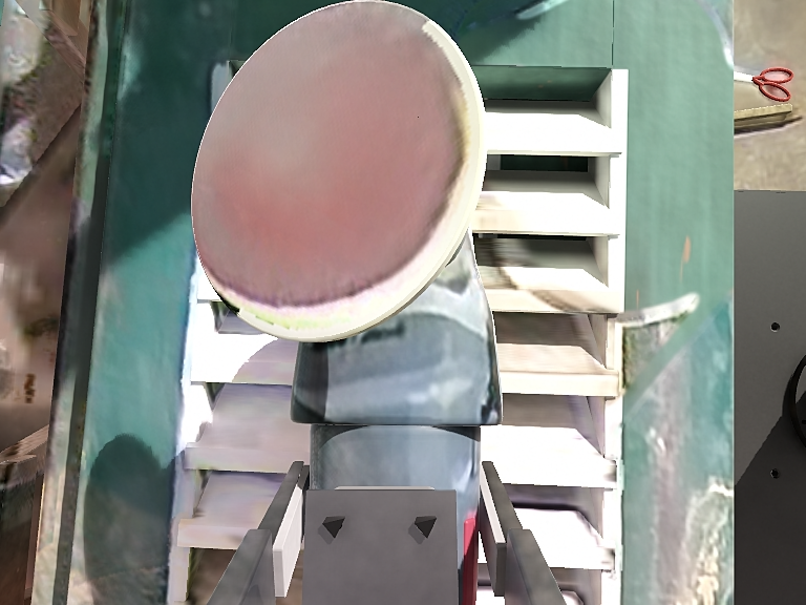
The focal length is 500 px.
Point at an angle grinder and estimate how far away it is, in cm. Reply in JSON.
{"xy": [327, 112], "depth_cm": 13.6}
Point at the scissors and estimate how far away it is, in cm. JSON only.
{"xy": [765, 80], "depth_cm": 112.2}
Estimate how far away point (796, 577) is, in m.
0.654
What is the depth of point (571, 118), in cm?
27.1
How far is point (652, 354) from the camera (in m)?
0.249
